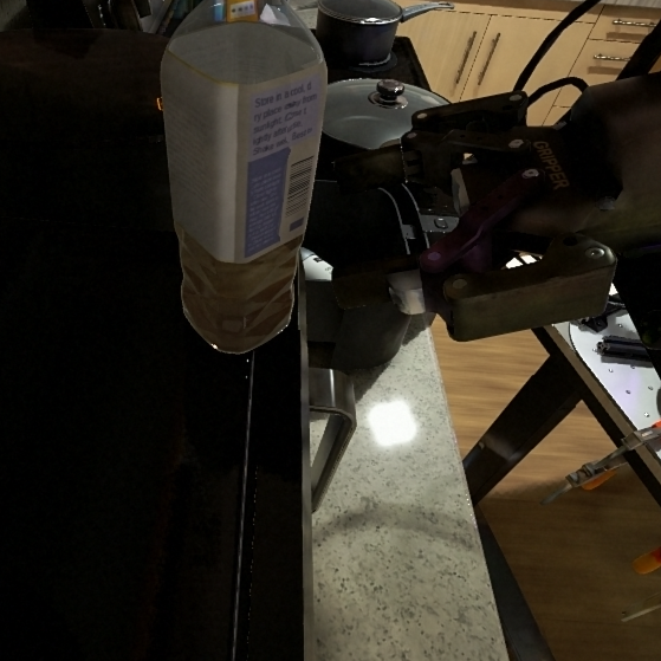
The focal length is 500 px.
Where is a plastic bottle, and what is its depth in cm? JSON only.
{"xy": [224, 66], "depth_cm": 17.8}
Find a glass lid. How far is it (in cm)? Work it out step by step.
Location: (345, 7)
Endpoints: (316, 1), (393, 1)
Apparent size = 393 - 316 = 77 px
Physical size ≈ 17.3 cm
Distance from the camera = focal length × physical size / apparent size = 500 × 17.3 / 77 = 112.3 cm
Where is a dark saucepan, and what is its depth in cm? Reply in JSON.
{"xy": [356, 49], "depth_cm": 111.3}
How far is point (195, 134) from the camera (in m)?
0.202
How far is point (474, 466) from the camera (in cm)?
121.5
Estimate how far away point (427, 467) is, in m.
0.566
